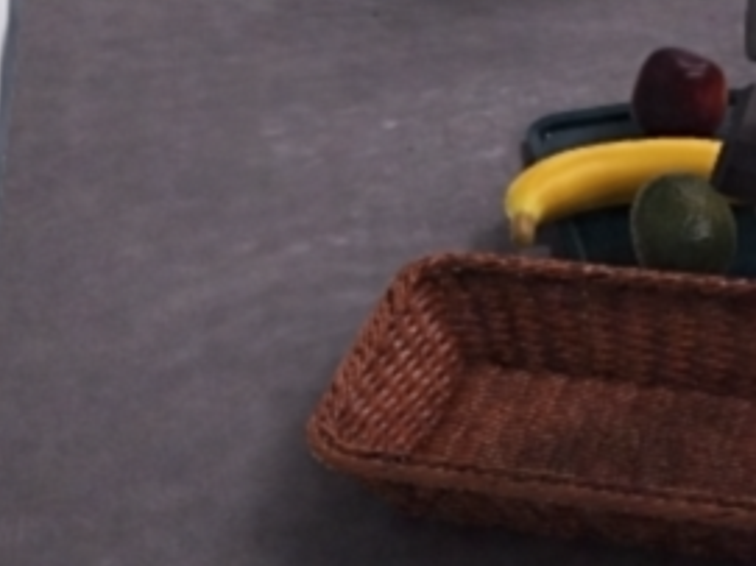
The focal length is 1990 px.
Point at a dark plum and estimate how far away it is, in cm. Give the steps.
Position in the image: (679, 98)
Edges: (630, 92), (728, 92)
Apparent span = 728 − 630 = 98 px
Real span ≈ 6.3 cm
Distance = focal length × real span ÷ apparent span = 1990 × 6.3 ÷ 98 = 127.9 cm
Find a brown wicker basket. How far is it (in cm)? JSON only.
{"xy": [617, 363], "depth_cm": 111.6}
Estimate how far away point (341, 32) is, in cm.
157.0
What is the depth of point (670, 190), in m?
1.169
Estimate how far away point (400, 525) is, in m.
1.053
